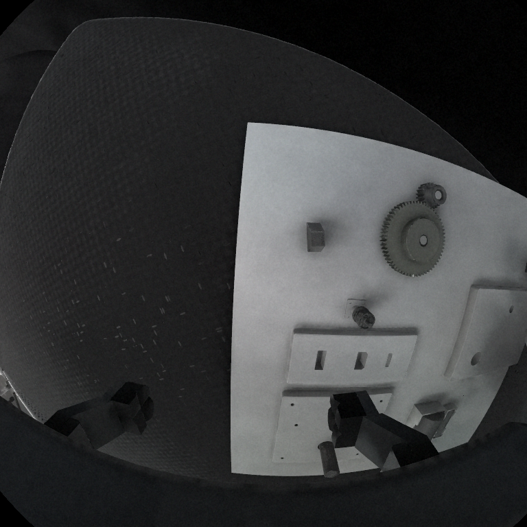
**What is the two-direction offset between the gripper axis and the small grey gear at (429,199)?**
5.5 in to the right, 3.9 in up

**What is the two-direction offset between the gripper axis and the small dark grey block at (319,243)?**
1.8 in to the right, 2.4 in up

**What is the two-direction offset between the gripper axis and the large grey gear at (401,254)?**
4.6 in to the right, 2.1 in up

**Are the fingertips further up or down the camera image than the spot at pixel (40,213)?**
down

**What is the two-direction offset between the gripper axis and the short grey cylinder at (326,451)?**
2.7 in to the right, 5.8 in down

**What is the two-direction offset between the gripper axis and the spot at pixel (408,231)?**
4.6 in to the right, 2.8 in up

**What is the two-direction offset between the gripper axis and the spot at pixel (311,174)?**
1.7 in to the right, 4.4 in up

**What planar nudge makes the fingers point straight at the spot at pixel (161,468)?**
5.8 in to the left, 10.1 in down

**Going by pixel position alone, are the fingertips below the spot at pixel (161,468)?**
no

